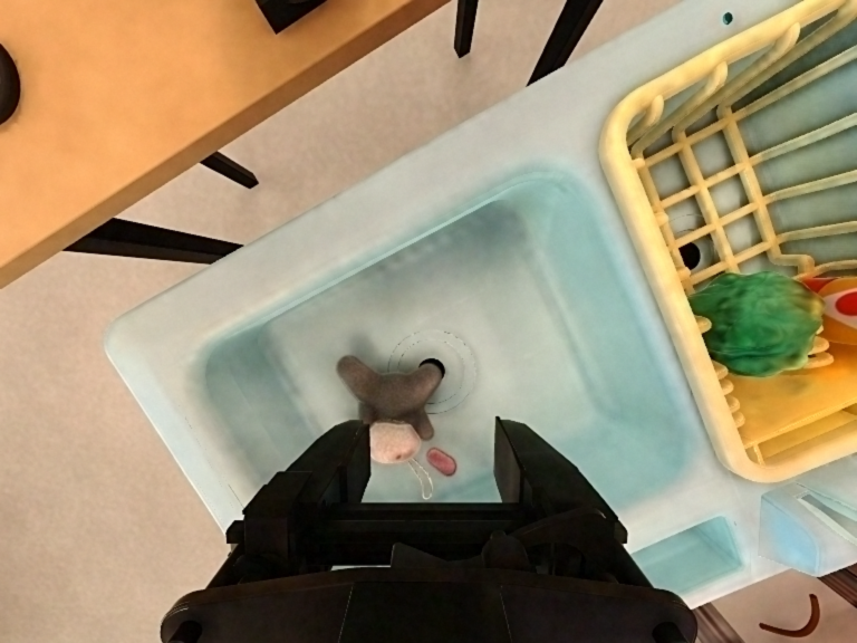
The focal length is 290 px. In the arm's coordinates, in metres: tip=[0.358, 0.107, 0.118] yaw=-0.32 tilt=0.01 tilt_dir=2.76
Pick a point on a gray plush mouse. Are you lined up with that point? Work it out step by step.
Gray plush mouse: at (407, 415)
Going straight down, the gripper lands at: (429, 393)
Gap right in the picture ≈ -0.013 m
Gap up in the picture ≈ -0.013 m
Picture right, in the arm's axes = (cos(yaw), sin(yaw)) = (cos(-0.32), sin(-0.32)) = (0.949, -0.315)
Picture up, in the arm's axes = (-sin(yaw), cos(yaw)) = (0.315, 0.949)
Move = gap right × picture right + gap up × picture up = -0.013 × (0.949, -0.315) + (-0.013) × (0.315, 0.949) = (-0.016, -0.008) m
New position = tip + move = (0.358, 0.107) + (-0.016, -0.008) = (0.342, 0.099) m
Length of the move = √((-0.016)² + (-0.008)²) = 0.018 m
Lined up (within 0.02 m)? 0.018 < 0.02, so yes
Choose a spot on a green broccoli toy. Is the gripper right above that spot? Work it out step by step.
Green broccoli toy: at (751, 326)
Going straight down, the gripper lands at: (429, 393)
Gap right in the picture ≈ 0.138 m
Gap up in the picture ≈ 0.047 m
Picture right, in the arm's axes = (cos(yaw), sin(yaw)) = (cos(-0.32), sin(-0.32)) = (0.949, -0.315)
Picture up, in the arm's axes = (-sin(yaw), cos(yaw)) = (0.315, 0.949)
Move = gap right × picture right + gap up × picture up = 0.138 × (0.949, -0.315) + 0.047 × (0.315, 0.949) = (0.146, 0.001) m
New position = tip + move = (0.358, 0.107) + (0.146, 0.001) = (0.504, 0.108) m
Length of the move = √(0.146² + 0.001²) = 0.146 m
Lined up (within 0.02 m)? 0.146 ≥ 0.02, so no
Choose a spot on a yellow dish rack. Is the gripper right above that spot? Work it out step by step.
Yellow dish rack: at (779, 443)
Going straight down, the gripper lands at: (429, 393)
Gap right in the picture ≈ 0.171 m
Gap up in the picture ≈ -0.012 m
Picture right, in the arm's axes = (cos(yaw), sin(yaw)) = (cos(-0.32), sin(-0.32)) = (0.949, -0.315)
Picture up, in the arm's axes = (-sin(yaw), cos(yaw)) = (0.315, 0.949)
Move = gap right × picture right + gap up × picture up = 0.171 × (0.949, -0.315) + (-0.012) × (0.315, 0.949) = (0.158, -0.065) m
New position = tip + move = (0.358, 0.107) + (0.158, -0.065) = (0.516, 0.042) m
Length of the move = √(0.158² + (-0.065)²) = 0.171 m
Lined up (within 0.02 m)? 0.171 ≥ 0.02, so no
